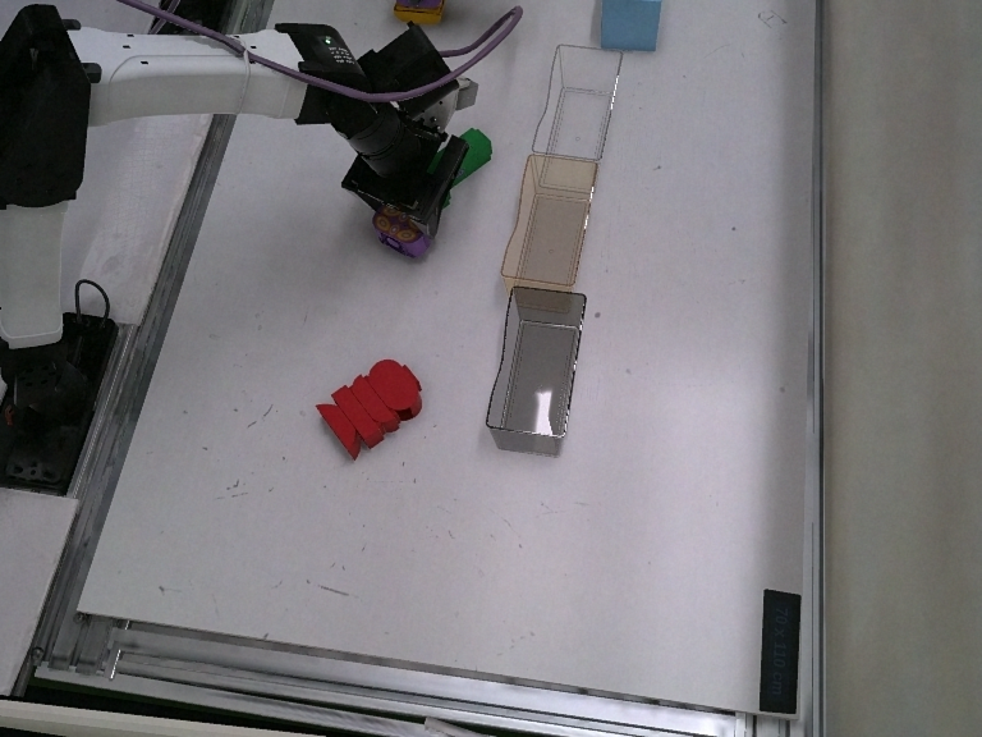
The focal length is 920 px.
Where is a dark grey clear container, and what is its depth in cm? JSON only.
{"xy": [551, 357], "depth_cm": 99.3}
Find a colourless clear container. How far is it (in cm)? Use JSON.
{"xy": [570, 124], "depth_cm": 112.0}
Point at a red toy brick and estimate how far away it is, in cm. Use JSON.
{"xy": [407, 401], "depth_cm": 95.4}
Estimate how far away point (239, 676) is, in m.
0.91
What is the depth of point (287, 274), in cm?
106.7
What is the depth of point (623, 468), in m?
0.94
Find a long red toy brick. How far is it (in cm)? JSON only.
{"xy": [372, 427], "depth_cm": 94.4}
